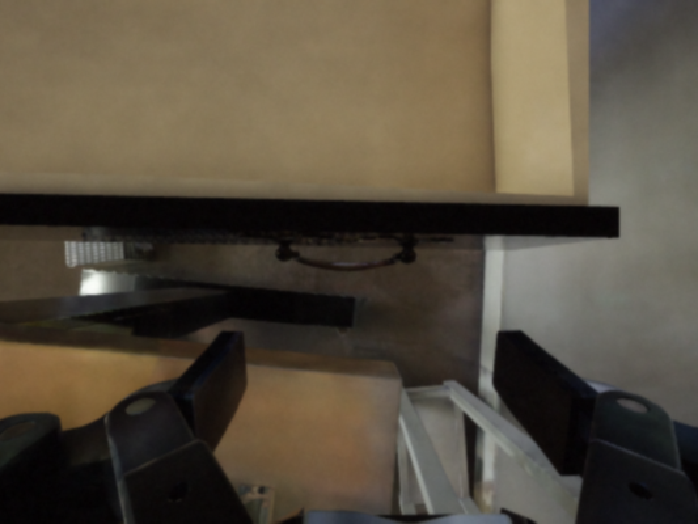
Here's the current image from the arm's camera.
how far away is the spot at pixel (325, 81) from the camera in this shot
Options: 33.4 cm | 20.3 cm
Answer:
20.3 cm
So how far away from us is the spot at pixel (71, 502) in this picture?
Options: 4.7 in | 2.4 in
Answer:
2.4 in
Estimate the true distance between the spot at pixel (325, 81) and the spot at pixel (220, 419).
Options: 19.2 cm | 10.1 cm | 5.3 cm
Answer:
19.2 cm
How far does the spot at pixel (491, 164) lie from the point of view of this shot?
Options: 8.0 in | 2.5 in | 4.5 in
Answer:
8.0 in
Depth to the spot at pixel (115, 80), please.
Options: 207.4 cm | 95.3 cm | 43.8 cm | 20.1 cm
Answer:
20.1 cm
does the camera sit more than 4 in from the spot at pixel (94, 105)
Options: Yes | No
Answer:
Yes
